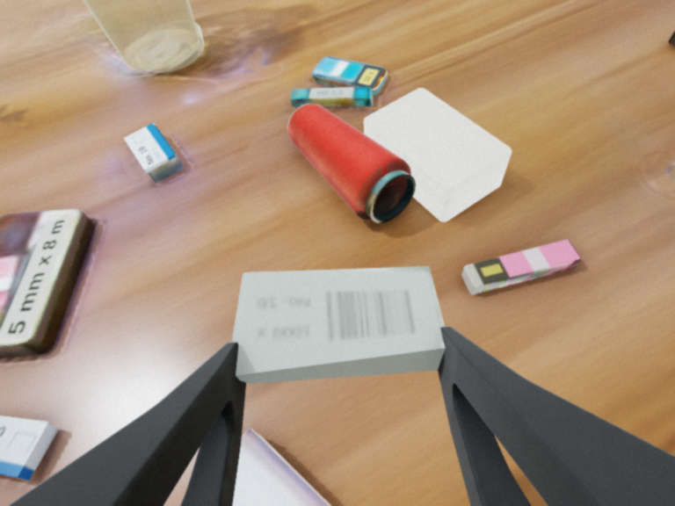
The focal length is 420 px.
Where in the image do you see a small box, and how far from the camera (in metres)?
(324, 304), 0.117 metres

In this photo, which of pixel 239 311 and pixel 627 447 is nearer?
pixel 627 447

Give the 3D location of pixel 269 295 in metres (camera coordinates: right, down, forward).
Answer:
(-0.019, 0.012, 0.120)

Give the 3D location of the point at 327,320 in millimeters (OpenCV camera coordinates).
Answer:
(-3, 18, 114)

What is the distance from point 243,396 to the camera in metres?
0.113

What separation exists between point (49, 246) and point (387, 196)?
25.0 cm

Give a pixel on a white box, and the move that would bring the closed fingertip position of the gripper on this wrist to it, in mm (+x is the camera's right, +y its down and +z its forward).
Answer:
[453, 146], offset (83, -104, 191)

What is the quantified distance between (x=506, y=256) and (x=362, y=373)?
0.198 m

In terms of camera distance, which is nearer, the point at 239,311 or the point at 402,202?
the point at 239,311

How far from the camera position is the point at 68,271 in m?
0.308

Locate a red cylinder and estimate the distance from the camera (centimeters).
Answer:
[353, 174], 29.1 centimeters

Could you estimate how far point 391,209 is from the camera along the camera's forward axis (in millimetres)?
317

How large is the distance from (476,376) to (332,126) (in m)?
0.267

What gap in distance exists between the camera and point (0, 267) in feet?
1.000

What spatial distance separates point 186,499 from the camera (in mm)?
91

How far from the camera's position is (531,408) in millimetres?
68

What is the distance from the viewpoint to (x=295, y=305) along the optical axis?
118 millimetres

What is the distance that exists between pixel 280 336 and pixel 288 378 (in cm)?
1.1

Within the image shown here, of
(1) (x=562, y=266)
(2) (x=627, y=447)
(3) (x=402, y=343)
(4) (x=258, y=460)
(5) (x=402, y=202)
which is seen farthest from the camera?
(5) (x=402, y=202)

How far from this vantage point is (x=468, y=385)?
8.9 cm
